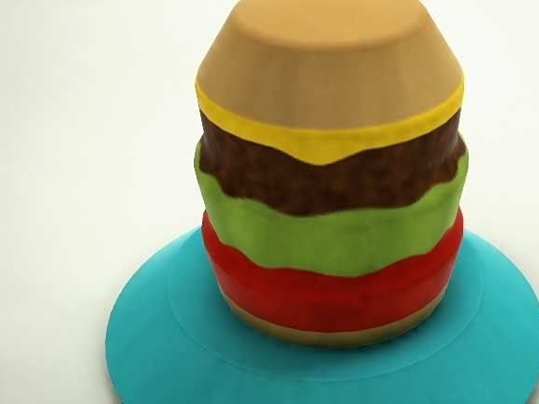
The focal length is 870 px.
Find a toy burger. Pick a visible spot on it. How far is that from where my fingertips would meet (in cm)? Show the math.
Where the fingertips would meet: at (327, 299), depth ≈ 11.8 cm
Toy burger: at (285, 161), depth ≈ 14.4 cm
Forward = object depth - fingertip depth = 14.4 - 11.8 = 2.6 cm
Right of the fingertips ≈ -0.8 cm
Down from the fingertips ≈ -2.0 cm
Straight-line distance = √(forward² + right² + down²) = √(2.6² + (-0.8)² + (-2.0)²) = 3.4 cm
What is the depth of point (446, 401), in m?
0.162
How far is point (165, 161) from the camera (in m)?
0.257
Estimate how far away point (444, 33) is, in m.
0.343
